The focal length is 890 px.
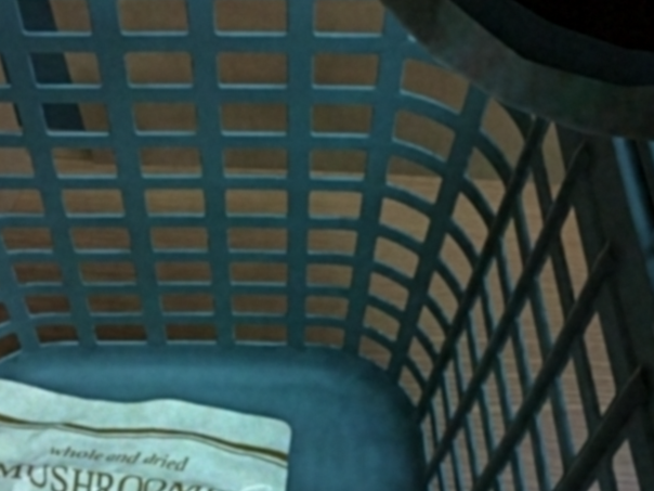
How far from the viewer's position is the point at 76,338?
49.7 cm

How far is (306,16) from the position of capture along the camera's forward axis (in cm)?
31.1

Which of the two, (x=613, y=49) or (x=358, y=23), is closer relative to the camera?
(x=613, y=49)

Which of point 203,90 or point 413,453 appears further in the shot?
point 413,453

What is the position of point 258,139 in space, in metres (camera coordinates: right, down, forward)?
(-0.027, -0.042, 0.351)

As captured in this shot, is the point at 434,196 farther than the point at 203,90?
Yes

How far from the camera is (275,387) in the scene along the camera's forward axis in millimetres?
453

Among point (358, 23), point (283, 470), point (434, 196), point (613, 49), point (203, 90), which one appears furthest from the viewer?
point (434, 196)

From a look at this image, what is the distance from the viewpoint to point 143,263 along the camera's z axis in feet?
1.316

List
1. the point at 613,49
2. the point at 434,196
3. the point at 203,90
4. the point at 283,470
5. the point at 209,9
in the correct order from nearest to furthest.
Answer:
the point at 613,49, the point at 209,9, the point at 203,90, the point at 283,470, the point at 434,196

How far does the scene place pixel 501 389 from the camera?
0.310 metres

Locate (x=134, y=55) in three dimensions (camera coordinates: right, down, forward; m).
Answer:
(-0.113, -0.111, 0.517)

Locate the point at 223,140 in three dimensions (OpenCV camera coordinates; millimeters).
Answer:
(-41, -42, 351)

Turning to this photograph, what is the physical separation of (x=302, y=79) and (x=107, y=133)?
0.264ft

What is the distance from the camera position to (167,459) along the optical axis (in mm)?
401

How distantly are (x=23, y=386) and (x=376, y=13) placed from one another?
273 millimetres

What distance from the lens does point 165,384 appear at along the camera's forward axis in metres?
0.451

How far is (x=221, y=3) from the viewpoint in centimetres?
49.2

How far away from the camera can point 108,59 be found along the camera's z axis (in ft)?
1.053

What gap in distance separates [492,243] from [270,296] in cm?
21.8

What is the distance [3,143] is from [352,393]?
0.210 m

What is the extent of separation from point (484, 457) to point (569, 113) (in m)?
0.465

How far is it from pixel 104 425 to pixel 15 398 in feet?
0.156
